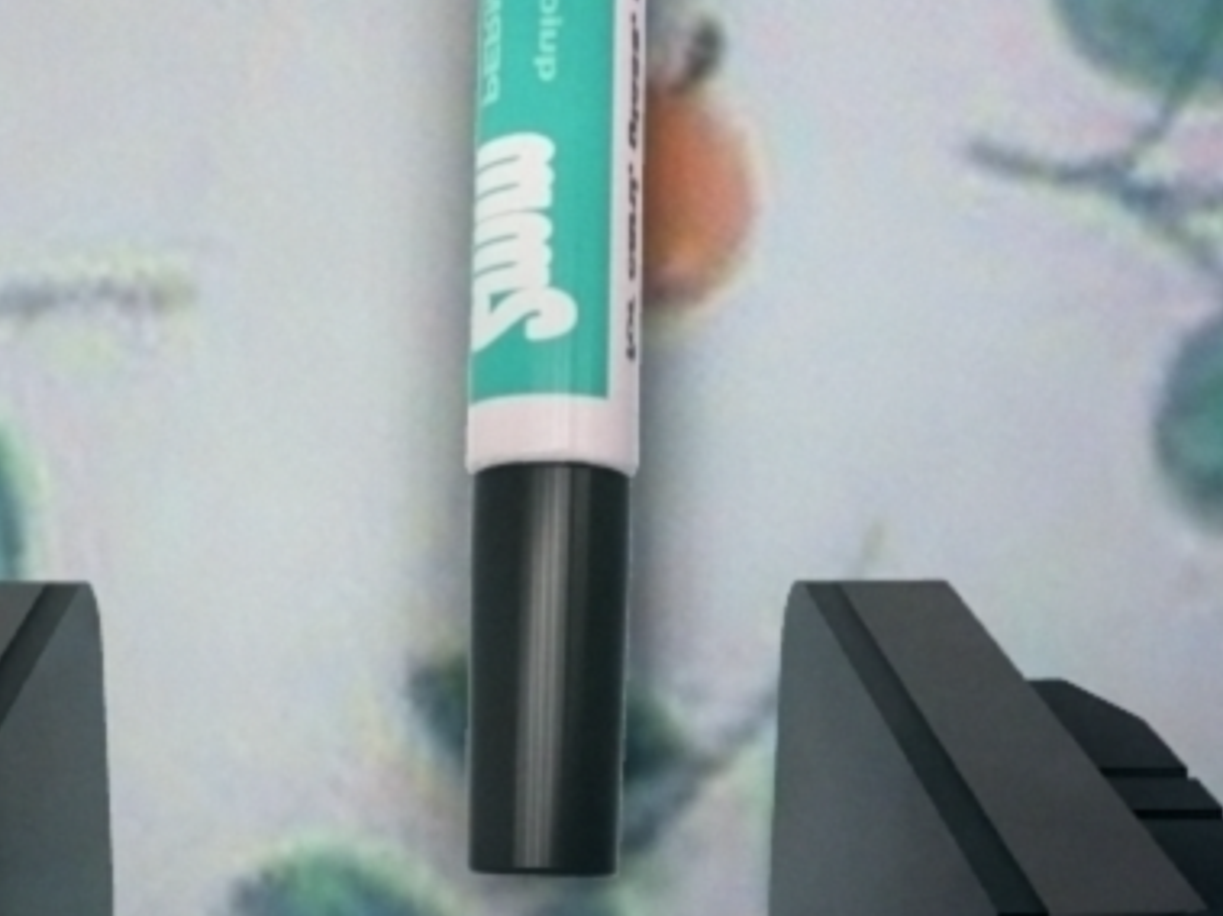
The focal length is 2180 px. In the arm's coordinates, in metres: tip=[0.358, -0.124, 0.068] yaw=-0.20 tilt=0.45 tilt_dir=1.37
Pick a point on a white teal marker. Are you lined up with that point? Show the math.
White teal marker: at (559, 20)
Spot straight below the gripper: (432, 850)
Offset right in the picture ~ 0.012 m
Offset up in the picture ~ 0.078 m
Picture right, in the arm's axes = (cos(yaw), sin(yaw)) = (cos(-0.20), sin(-0.20)) = (0.980, -0.199)
Picture up, in the arm's axes = (-sin(yaw), cos(yaw)) = (0.199, 0.980)
Move = offset right * picture right + offset up * picture up = 0.012 * (0.980, -0.199) + 0.078 * (0.199, 0.980) = (0.027, 0.074) m
New position = tip + move = (0.358, -0.124) + (0.027, 0.074) = (0.385, -0.050) m
Length of the move = sqrt(0.027**2 + 0.074**2) = 0.079 m
Lined up (within 0.02 m)? 0.079 >= 0.02, so no
